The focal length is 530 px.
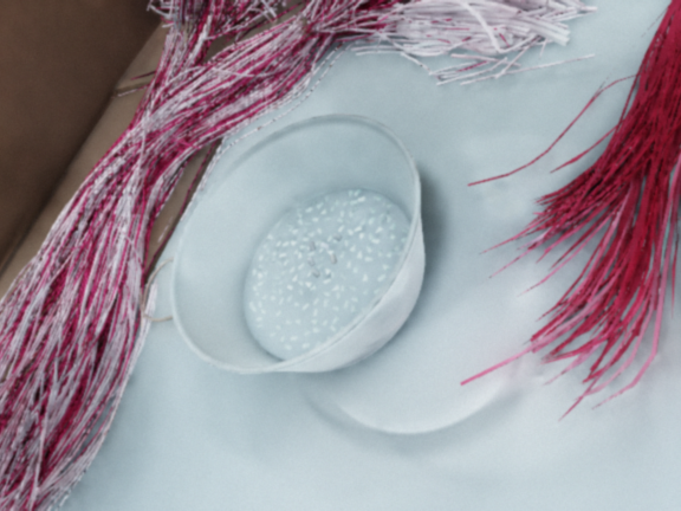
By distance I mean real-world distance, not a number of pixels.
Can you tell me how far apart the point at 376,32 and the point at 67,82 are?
11.84 inches

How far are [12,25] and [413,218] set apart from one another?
414 millimetres

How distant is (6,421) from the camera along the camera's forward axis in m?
0.305

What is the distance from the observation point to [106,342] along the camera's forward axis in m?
0.311

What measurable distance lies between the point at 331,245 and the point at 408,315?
50mm

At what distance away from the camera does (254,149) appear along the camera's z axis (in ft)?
0.856

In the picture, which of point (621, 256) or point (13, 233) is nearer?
point (621, 256)

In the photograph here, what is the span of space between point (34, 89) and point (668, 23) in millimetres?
455

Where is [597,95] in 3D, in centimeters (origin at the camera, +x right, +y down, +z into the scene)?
(11.0, -6.9, 23.6)

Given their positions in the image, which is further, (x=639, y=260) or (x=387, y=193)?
(x=387, y=193)

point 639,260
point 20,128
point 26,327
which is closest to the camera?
point 639,260

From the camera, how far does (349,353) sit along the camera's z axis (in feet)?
0.678

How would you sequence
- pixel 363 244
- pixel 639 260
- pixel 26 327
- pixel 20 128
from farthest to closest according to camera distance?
pixel 20 128 > pixel 26 327 > pixel 363 244 > pixel 639 260

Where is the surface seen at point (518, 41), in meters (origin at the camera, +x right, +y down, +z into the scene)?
(0.088, -0.106, 0.269)

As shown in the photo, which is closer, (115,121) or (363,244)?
(363,244)

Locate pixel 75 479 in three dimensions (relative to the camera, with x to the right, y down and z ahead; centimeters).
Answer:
(-14.5, 12.2, 27.7)

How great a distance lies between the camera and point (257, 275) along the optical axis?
0.267m

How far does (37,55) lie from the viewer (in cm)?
43.5

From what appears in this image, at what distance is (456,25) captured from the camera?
11.43 inches

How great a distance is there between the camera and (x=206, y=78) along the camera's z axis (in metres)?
0.357

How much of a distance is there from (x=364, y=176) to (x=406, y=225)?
36mm

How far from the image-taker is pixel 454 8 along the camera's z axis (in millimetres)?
292

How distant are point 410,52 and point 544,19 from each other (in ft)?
0.231
